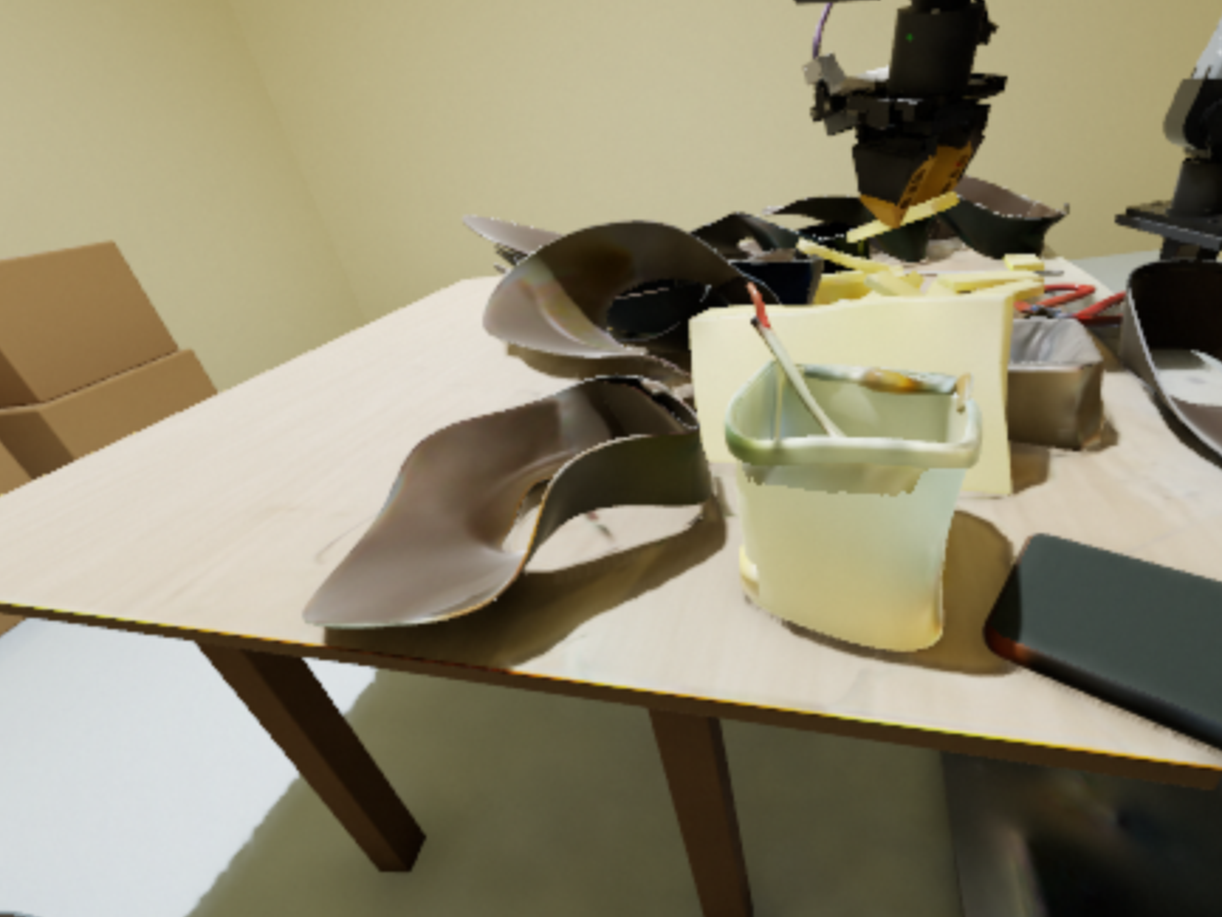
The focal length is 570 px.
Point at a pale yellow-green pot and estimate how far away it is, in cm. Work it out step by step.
Position in the image: (864, 560)
Edge pixels: (736, 498), (953, 513)
Apparent size = √((953 - 736)² + (513 - 498)²) = 218 px
True size ≈ 8.1 cm
Depth = focal length · true size / apparent size = 570 · 8.1 / 218 = 21.2 cm
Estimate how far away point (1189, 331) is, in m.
0.411
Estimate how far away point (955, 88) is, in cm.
40.0
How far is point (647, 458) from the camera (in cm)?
27.8
